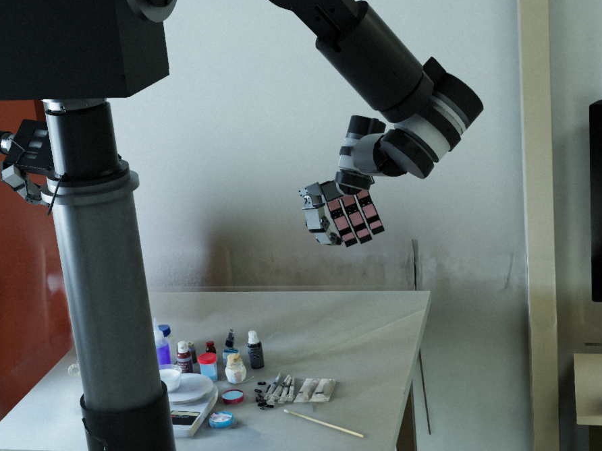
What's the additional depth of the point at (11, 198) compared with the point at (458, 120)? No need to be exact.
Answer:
1.6 metres
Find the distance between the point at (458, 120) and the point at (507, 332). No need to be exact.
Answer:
1.6 metres
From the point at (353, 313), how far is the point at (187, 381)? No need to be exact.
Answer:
0.6 metres
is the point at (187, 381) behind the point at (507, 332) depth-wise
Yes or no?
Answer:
No
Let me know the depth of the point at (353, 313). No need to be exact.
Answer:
3.1 metres
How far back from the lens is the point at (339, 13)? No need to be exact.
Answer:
1.8 metres
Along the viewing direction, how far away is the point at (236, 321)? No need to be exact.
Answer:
3.1 metres
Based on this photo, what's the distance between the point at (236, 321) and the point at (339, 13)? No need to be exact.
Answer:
1.4 metres
